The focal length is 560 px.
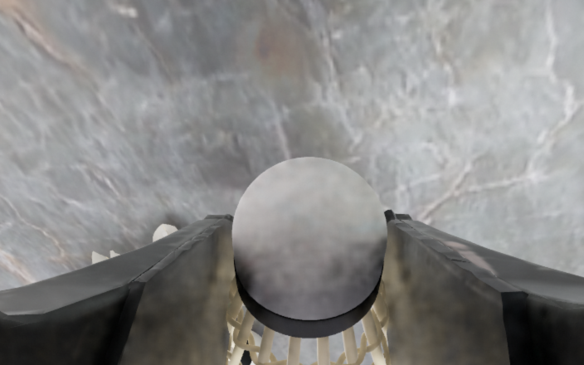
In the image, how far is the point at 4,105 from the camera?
7.14 inches

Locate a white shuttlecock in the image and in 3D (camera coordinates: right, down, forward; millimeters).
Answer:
(304, 254), at (2, 11, 82)

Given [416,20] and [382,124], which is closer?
[416,20]

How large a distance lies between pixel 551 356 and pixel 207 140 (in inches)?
5.62

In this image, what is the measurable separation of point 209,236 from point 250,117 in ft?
0.27

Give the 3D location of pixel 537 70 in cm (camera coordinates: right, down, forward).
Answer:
(6.5, -3.0, 14.8)

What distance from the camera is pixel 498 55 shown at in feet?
0.48

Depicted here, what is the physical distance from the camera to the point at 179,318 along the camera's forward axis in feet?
0.24

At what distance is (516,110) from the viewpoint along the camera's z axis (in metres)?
0.16

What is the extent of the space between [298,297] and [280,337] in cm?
17.1

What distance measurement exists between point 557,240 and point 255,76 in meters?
0.12

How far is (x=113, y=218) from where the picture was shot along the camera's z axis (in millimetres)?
211

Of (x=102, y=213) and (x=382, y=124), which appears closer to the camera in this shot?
(x=382, y=124)

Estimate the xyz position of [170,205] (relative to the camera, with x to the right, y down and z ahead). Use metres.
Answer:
(-0.044, 0.008, 0.202)

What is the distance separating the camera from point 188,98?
6.67 inches

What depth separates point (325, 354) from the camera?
0.10 metres

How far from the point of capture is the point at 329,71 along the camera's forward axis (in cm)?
15.7

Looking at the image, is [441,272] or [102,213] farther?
[102,213]
